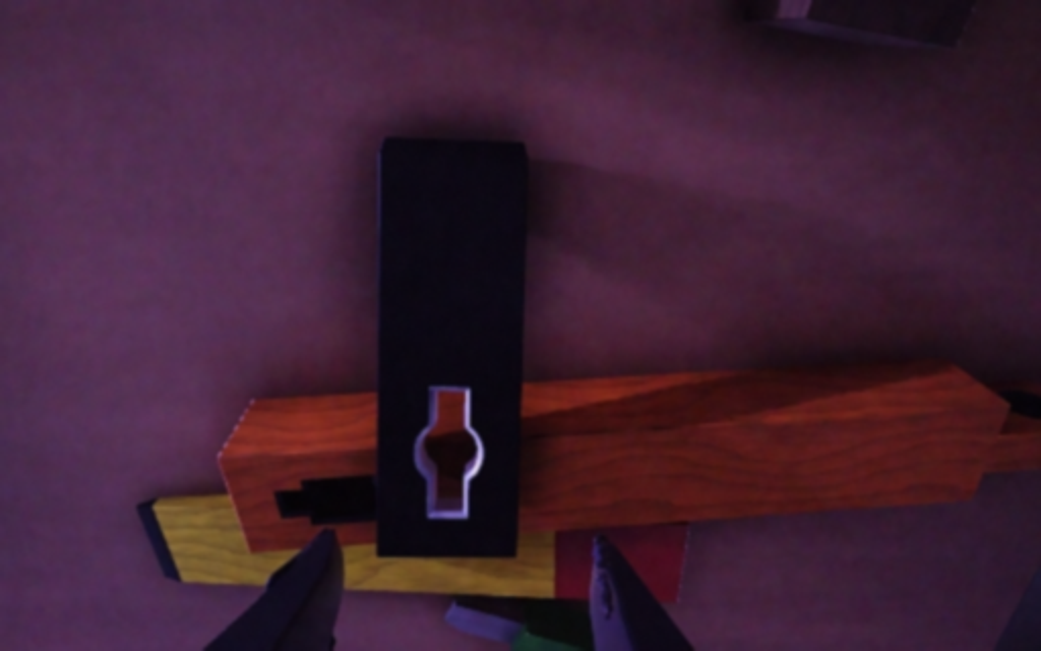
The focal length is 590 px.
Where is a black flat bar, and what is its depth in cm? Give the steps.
Pixel: (432, 251)
Opposite edges: (450, 556), (453, 138)
Size in pixels = sqrt((453 - 450)**2 + (556 - 138)**2) = 418 px
True size ~ 7.6 cm
Depth = focal length * true size / size in pixels = 590 * 7.6 / 418 = 10.7 cm
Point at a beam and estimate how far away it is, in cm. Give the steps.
Pixel: (836, 454)
Opposite edges: (774, 368), (783, 514)
Size in pixels = sqrt((783 - 774)**2 + (514 - 368)**2) = 146 px
True size ~ 3.2 cm
Depth = focal length * true size / size in pixels = 590 * 3.2 / 146 = 12.9 cm
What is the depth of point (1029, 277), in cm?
12.9
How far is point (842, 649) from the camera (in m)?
0.186
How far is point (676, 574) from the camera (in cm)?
13.8
